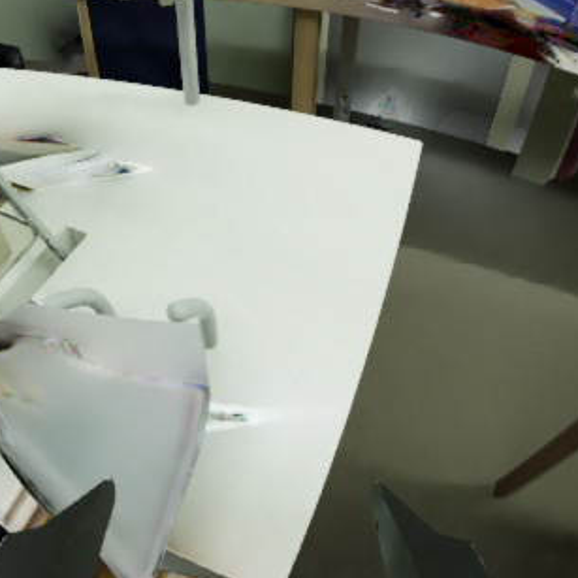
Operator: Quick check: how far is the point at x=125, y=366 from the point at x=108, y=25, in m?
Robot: Approximately 1.157 metres
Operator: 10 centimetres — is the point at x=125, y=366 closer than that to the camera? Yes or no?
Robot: No
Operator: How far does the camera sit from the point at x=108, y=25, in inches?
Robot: Approximately 39.8 inches
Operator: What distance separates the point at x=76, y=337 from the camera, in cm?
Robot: Approximately 19.5 centimetres
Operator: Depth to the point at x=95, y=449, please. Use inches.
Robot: Approximately 6.8 inches
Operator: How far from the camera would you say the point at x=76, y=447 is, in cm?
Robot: Approximately 17.4 centimetres
